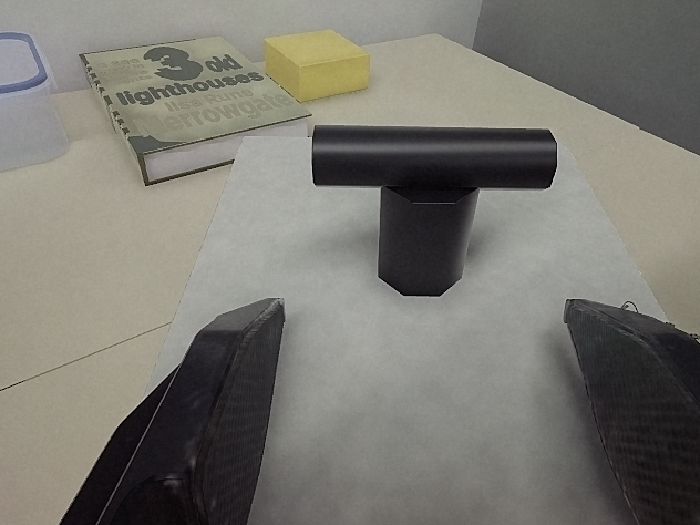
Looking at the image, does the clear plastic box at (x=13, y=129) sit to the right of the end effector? no
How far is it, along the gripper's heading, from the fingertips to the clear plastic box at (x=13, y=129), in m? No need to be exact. 0.32 metres.
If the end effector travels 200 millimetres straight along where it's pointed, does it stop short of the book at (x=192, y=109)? yes
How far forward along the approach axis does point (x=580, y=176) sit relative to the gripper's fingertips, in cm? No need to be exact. Close to 7 centimetres.
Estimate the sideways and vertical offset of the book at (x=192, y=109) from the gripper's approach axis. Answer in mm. It's 191 millimetres left and 32 millimetres down in the gripper's frame.
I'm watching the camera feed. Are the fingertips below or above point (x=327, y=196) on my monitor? In the picture, the fingertips are below point (x=327, y=196).
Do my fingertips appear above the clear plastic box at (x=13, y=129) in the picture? No.
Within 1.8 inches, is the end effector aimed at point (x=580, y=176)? no
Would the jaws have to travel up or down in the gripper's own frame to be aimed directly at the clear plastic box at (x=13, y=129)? The gripper should go down.
